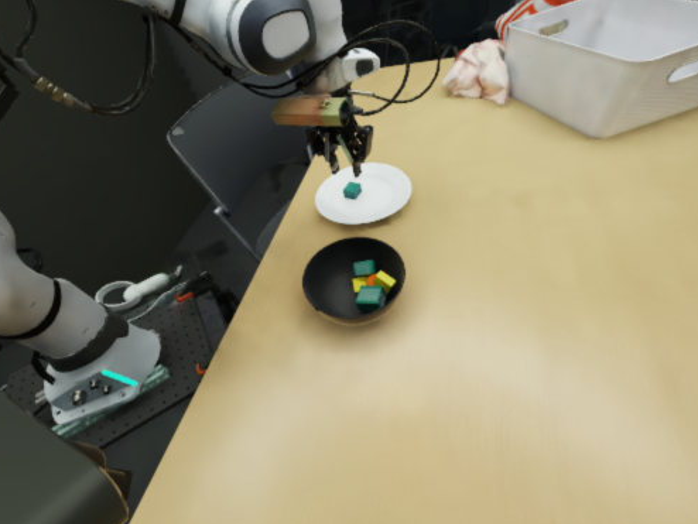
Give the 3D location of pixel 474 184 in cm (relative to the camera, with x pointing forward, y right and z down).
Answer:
(72.1, 27.1, -16.9)

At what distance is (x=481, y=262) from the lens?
1.895 ft

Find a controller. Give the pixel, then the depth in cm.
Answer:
(157, 280), 77.8 cm

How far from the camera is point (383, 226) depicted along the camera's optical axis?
0.676m

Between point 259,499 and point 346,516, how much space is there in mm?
114

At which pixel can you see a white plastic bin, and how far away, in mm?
(637, 36), 873 mm

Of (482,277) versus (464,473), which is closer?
(464,473)

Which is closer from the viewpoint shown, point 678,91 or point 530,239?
point 530,239

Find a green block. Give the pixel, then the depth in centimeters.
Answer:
(365, 300), 51.8 centimeters

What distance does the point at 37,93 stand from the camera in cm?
143.9

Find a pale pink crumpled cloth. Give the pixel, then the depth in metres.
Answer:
(483,62), 0.951 metres

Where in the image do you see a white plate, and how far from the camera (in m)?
(376,191), 0.758 m

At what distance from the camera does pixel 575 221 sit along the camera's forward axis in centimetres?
60.8

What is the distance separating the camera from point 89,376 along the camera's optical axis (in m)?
0.505

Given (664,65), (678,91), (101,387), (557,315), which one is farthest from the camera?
(678,91)

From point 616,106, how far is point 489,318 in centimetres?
55.2

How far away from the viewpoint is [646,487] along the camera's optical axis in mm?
351

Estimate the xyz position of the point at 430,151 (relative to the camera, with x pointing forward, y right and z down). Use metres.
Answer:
(0.833, 0.203, -0.282)

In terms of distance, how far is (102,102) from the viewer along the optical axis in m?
1.747

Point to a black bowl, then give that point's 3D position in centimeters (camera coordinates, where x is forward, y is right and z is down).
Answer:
(327, 288), at (57.8, -4.6, 5.3)

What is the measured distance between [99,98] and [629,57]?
2.406m

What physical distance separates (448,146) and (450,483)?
74.1cm

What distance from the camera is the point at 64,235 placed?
5.178 ft
